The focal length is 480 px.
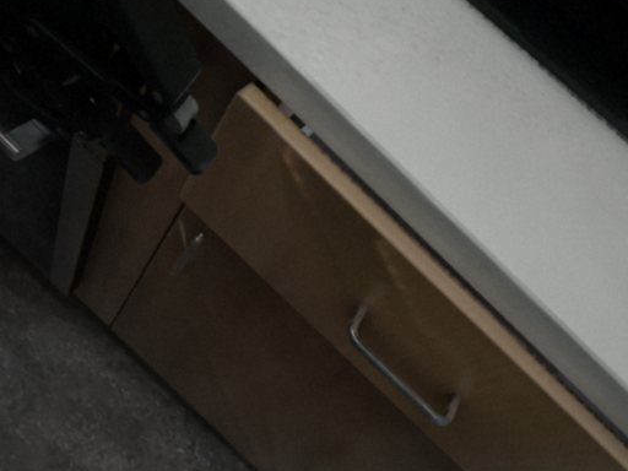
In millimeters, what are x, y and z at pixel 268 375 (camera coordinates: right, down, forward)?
(-63, 187, 640)

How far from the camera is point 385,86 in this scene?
327 mm

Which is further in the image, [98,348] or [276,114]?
[98,348]

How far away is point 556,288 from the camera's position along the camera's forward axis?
325mm

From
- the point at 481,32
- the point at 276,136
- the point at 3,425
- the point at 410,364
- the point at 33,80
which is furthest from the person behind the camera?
the point at 3,425

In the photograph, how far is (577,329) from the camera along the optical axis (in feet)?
1.043

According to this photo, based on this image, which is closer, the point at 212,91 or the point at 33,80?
the point at 33,80

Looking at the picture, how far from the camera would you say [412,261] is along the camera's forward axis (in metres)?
0.325

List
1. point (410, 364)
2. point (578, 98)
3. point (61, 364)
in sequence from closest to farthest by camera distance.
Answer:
point (410, 364), point (578, 98), point (61, 364)

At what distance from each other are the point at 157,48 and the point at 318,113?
13.3 centimetres

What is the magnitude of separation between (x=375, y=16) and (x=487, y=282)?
0.210 meters

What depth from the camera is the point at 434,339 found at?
0.362m

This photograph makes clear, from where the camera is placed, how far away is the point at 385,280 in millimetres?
349

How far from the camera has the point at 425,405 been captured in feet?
1.207

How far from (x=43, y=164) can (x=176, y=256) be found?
0.639 feet

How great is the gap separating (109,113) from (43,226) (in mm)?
504

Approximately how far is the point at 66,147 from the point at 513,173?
43.6 cm

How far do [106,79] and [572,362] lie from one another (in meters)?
0.325

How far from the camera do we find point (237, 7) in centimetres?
28.7

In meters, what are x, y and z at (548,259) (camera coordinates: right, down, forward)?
(0.157, 0.016, 0.335)

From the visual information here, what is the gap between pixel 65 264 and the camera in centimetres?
72.3

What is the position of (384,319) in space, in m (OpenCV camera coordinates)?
(0.054, 0.065, 0.378)
